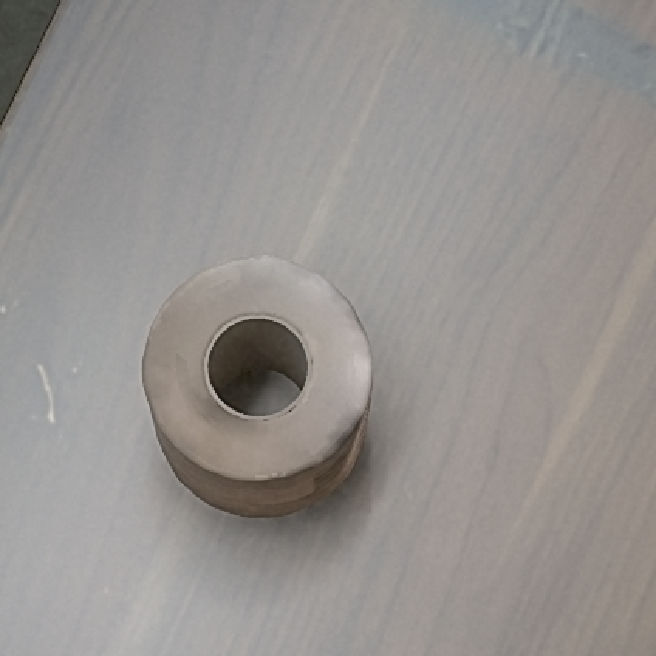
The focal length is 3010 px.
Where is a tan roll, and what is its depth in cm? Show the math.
Pixel: (293, 308)
Endpoints: (144, 386), (372, 386)
Span in the image = 372 - 144 = 228 px
Physical span: about 7.1 cm
Distance from the camera = focal length * physical span / span in the image = 3010 * 7.1 / 228 = 93.7 cm
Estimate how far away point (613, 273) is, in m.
1.034
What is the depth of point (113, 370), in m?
1.018
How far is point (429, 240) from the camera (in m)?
1.030
